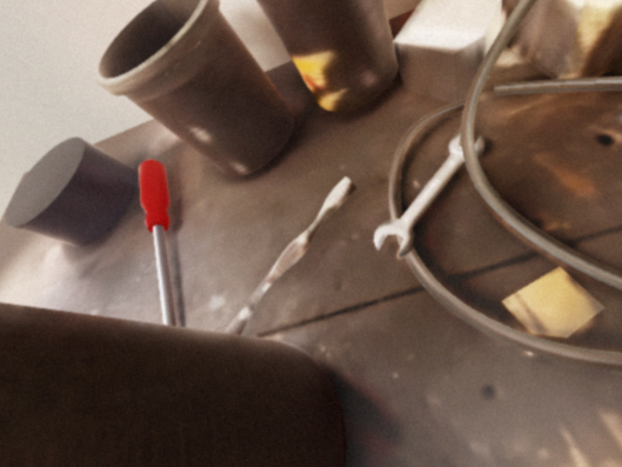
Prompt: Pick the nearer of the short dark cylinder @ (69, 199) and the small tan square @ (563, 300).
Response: The small tan square.

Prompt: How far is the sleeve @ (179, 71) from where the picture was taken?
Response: 20.7 centimeters.

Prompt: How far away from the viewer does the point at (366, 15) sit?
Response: 20.1 centimeters.

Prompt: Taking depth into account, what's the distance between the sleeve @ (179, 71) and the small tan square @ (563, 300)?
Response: 27.1 centimeters.

